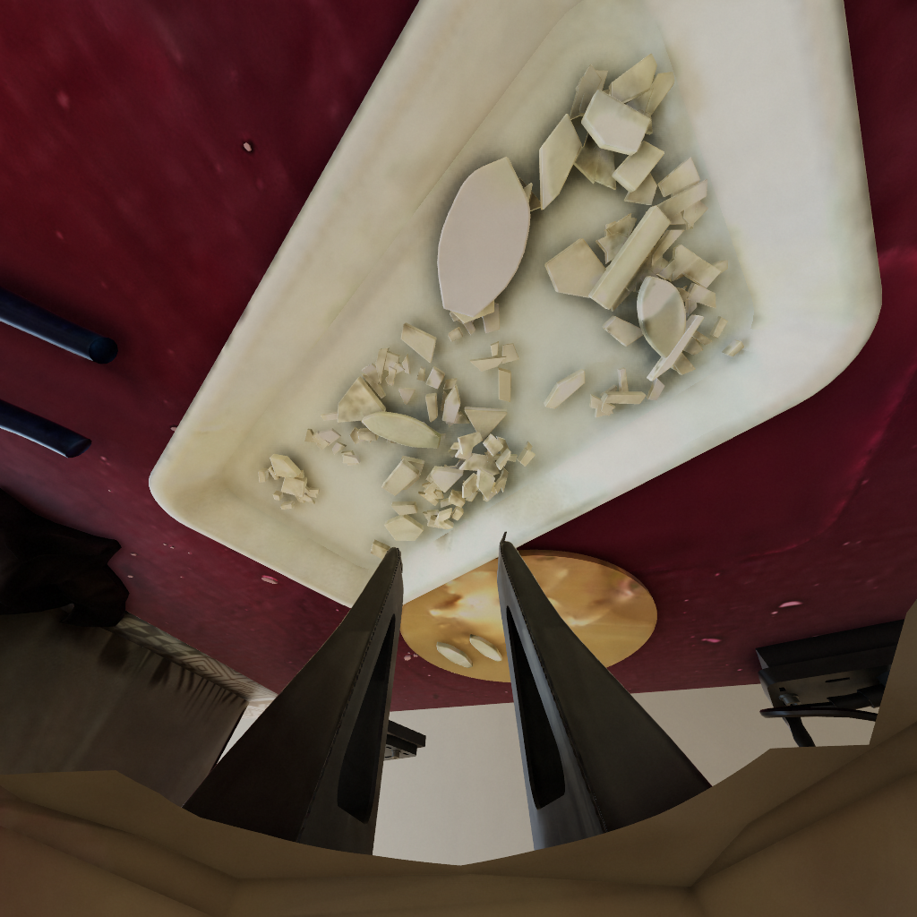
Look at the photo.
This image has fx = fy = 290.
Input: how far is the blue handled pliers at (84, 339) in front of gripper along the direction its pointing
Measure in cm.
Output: 5.7
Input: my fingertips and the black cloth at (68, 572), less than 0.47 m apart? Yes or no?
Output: yes
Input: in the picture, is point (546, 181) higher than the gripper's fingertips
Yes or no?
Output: yes
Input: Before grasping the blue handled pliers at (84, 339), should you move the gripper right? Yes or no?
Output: no
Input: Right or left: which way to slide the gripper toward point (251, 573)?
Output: left
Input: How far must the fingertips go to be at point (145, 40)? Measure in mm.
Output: 171
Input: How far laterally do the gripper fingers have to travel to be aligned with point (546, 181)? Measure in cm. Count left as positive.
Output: -2.9
